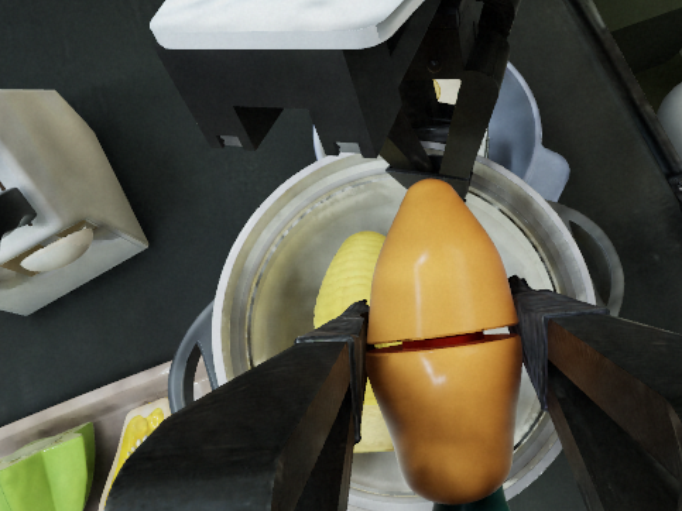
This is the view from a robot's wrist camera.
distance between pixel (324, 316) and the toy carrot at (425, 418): 93 millimeters
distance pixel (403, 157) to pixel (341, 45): 98 millimeters
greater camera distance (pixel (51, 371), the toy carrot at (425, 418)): pixel (51, 371)
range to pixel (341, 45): 85 millimeters
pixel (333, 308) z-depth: 212 millimeters
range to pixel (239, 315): 200 millimeters
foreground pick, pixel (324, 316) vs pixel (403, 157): pixel (403, 157)
